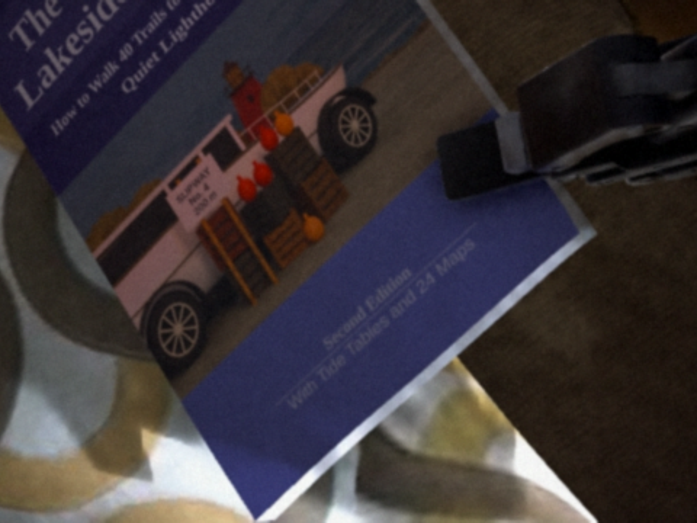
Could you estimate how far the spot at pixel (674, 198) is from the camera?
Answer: 41.6 inches
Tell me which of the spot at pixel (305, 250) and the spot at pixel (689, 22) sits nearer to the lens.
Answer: The spot at pixel (305, 250)
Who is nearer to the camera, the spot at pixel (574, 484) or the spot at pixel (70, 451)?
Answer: The spot at pixel (70, 451)
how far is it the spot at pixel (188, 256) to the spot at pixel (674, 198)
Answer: 13.7 inches
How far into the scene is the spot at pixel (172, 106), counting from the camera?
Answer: 30.9 inches
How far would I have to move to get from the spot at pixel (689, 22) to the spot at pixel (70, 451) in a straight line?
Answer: 35.3 inches
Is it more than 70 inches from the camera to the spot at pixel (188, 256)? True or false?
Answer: False
